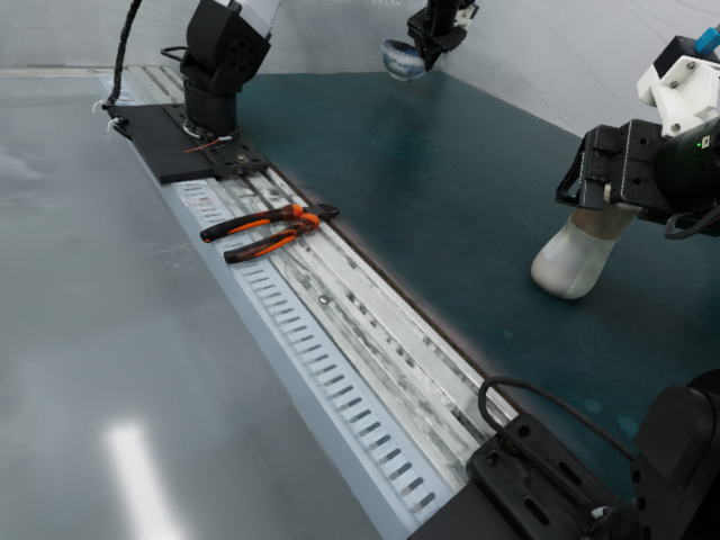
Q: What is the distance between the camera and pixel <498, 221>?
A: 20.9 in.
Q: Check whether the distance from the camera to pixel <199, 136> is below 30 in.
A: Yes.
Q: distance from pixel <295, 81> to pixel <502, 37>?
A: 21.6 in.
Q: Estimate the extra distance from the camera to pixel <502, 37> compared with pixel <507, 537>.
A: 29.8 in.
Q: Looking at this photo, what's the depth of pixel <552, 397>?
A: 10.2 in.
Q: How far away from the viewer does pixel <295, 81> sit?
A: 32.2 in.
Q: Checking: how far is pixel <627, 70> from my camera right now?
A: 31.7 in.
